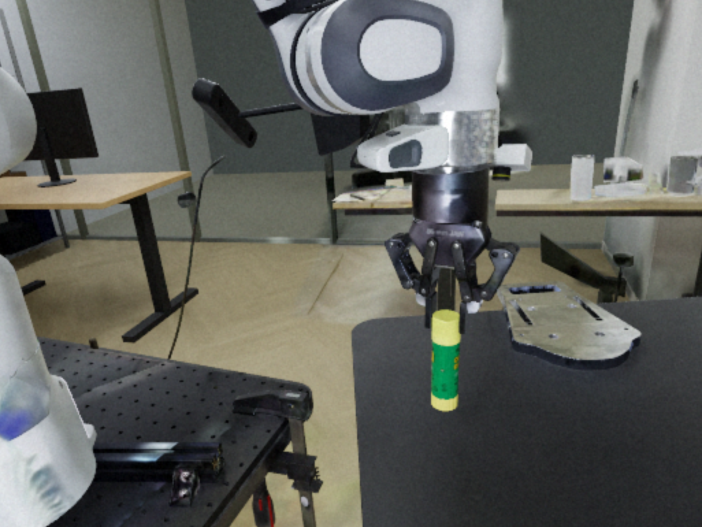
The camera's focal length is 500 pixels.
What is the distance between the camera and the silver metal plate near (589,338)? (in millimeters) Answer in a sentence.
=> In this image, the depth of the silver metal plate near (589,338) is roughly 780mm.
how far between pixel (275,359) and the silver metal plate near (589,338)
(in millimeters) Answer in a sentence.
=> The distance of pixel (275,359) from the silver metal plate near (589,338) is about 1642mm.
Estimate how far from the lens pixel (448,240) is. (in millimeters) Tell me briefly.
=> From the viewpoint of this photo, pixel (448,240) is 515mm away.
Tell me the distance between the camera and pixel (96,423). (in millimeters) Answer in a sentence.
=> As far as I can tell, pixel (96,423) is 631mm from the camera.
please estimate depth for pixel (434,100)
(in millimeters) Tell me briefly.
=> Pixel (434,100) sits 444mm from the camera.
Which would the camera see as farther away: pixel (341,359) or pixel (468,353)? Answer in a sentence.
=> Comparing pixel (468,353) and pixel (341,359), the more distant object is pixel (341,359).
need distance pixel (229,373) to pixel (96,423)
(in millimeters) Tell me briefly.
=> Going straight from pixel (229,373) to pixel (96,423) covers 194mm.
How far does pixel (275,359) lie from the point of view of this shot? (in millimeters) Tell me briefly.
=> Pixel (275,359) appears at a camera distance of 2231mm.
